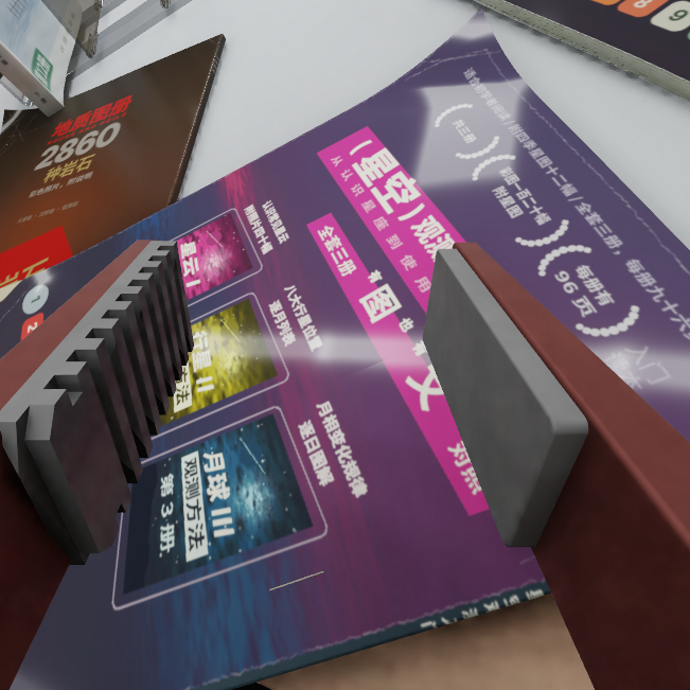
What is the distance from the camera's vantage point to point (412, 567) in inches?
4.29

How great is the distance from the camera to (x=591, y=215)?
5.11 inches

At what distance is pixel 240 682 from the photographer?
0.363 ft

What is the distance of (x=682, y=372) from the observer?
10.8 centimetres

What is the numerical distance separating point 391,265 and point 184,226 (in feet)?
0.334

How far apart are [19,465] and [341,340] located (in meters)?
0.109

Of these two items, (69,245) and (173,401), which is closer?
(173,401)

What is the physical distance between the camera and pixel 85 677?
0.123 metres

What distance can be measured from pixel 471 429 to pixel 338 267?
104mm

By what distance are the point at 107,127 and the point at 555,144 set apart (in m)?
0.277

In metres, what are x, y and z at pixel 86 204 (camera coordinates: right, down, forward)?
(-0.153, -0.084, 0.244)

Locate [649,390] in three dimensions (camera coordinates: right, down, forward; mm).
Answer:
(73, 11, 108)

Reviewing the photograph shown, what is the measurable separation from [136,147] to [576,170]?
9.40 inches

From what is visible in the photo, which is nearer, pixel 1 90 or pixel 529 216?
pixel 529 216

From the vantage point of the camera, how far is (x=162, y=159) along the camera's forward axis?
0.770ft

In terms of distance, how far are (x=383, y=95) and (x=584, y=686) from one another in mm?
207

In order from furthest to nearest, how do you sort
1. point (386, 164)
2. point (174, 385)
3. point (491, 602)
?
1. point (386, 164)
2. point (491, 602)
3. point (174, 385)

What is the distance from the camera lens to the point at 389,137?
170 mm

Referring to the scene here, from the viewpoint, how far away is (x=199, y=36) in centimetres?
29.9

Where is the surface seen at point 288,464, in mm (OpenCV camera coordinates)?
(-17, 35, 129)

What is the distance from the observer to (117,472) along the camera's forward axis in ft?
0.154

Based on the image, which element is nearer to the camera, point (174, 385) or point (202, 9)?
point (174, 385)

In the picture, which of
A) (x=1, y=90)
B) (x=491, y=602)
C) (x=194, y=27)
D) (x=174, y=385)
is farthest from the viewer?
(x=1, y=90)
